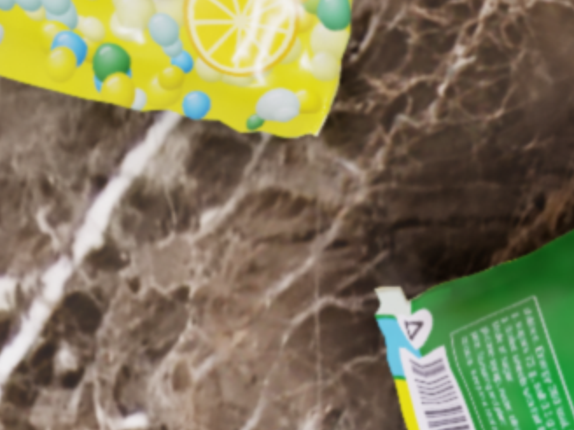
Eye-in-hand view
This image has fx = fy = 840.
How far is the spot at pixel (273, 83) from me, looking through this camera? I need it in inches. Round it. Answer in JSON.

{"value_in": 8}

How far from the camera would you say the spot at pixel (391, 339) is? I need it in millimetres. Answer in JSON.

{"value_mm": 205}

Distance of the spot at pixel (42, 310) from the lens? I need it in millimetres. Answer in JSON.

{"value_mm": 247}

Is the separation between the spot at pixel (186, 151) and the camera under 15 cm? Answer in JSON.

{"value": false}

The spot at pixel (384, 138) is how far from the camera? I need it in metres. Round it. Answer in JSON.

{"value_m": 0.23}

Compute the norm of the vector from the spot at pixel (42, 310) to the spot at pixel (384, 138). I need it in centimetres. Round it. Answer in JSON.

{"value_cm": 11}

